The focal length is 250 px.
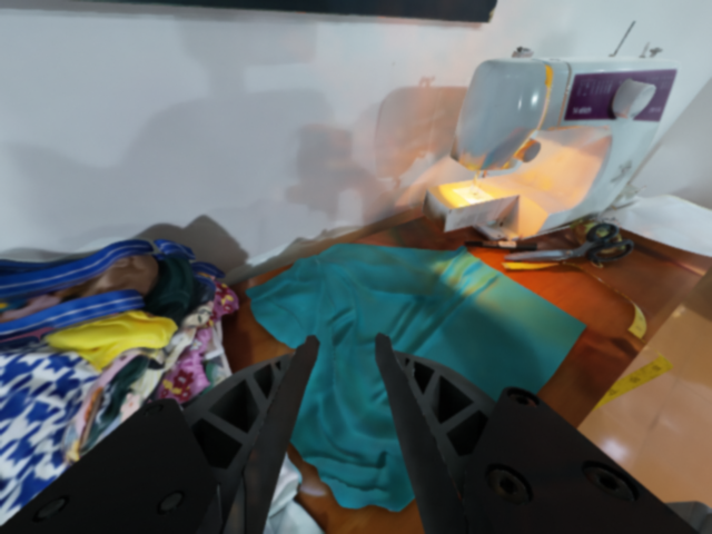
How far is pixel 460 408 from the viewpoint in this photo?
0.07m

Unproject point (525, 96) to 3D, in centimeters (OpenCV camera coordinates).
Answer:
(22.6, -22.8, 33.0)

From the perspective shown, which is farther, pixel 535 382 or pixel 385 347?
pixel 535 382

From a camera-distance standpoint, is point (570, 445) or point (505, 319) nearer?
point (570, 445)

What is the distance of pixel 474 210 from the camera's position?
1.577 ft

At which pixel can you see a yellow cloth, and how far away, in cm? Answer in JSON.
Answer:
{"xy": [106, 336], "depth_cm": 21.8}

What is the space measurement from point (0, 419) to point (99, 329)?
0.07 meters

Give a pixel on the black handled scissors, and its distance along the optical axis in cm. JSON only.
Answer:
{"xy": [541, 256], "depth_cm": 49.5}

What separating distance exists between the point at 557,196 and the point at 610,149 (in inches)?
3.91

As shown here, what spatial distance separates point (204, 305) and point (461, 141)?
46.7 cm

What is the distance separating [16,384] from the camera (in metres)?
0.18

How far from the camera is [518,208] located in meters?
0.51

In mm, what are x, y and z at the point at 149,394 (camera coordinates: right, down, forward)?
(-206, 127, 247)

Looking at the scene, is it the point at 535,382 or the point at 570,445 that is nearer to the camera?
the point at 570,445

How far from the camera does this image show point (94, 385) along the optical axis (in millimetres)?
207

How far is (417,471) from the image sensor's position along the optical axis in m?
0.06

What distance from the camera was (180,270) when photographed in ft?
0.94

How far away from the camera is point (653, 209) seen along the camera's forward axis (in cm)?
54.6

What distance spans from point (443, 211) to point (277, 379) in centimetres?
46.1

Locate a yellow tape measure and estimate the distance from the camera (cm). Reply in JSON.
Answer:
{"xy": [630, 379], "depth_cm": 37.9}
